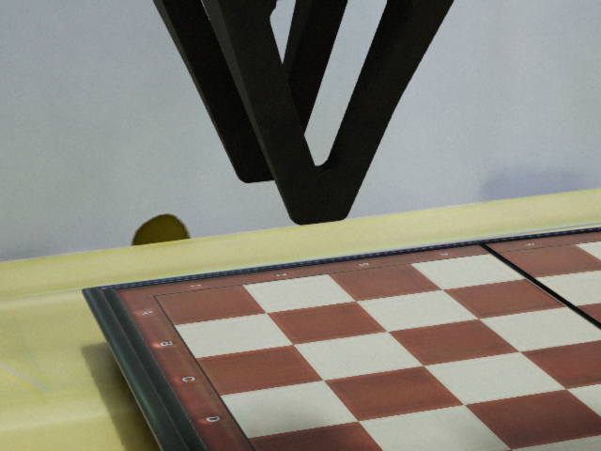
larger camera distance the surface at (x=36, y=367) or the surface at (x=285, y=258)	the surface at (x=285, y=258)
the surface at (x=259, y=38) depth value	354 mm
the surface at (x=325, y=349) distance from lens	518 mm
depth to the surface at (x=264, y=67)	360 mm
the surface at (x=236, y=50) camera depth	355 mm
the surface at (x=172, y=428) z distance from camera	459 mm
